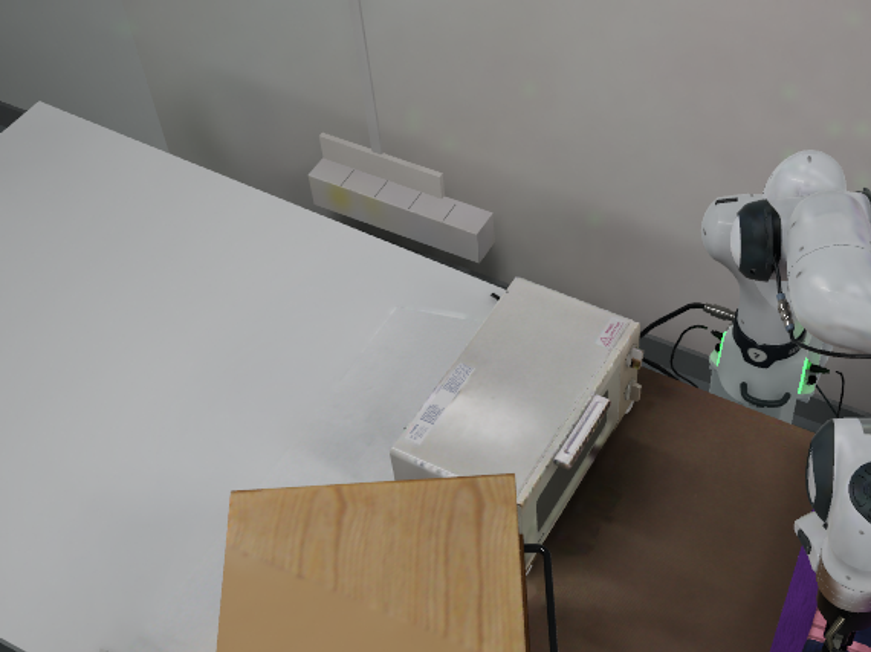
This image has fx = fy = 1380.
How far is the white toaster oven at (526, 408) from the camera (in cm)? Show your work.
Real size ≈ 26.6 cm
Endpoints: (453, 360), (598, 455)
Apparent size = sqrt((598 - 453)^2 + (455 - 360)^2) = 173 px
Distance from the camera = focal length * real size / apparent size = 1380 * 26.6 / 173 = 212.2 cm
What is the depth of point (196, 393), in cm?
217.2
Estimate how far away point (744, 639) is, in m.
1.915
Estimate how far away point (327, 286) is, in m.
2.309
